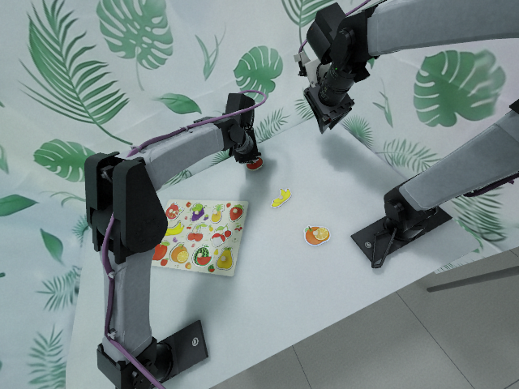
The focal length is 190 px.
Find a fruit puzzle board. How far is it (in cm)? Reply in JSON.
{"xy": [184, 250], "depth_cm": 57.2}
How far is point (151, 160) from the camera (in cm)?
26.7
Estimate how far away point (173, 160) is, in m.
0.305
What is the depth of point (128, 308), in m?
0.296
